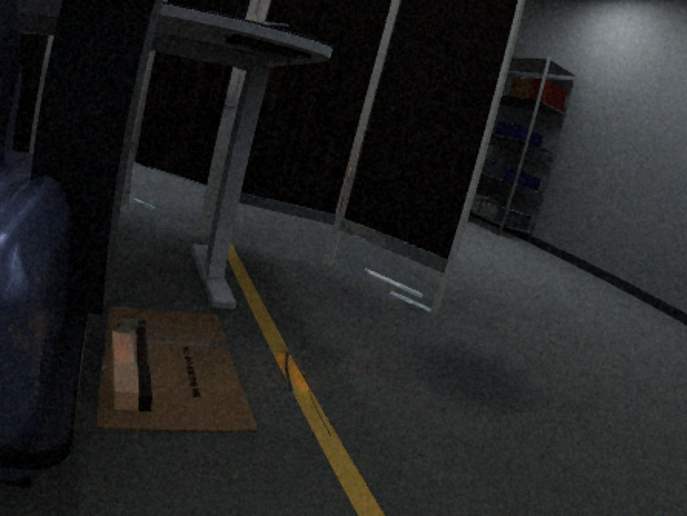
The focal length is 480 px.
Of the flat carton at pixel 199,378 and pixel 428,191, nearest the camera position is the flat carton at pixel 199,378.
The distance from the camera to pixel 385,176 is 1.78 m.
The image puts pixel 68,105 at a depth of 0.60 m.
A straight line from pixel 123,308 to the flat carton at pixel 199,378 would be 0.33 m long.
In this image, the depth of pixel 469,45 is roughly 1.54 m.
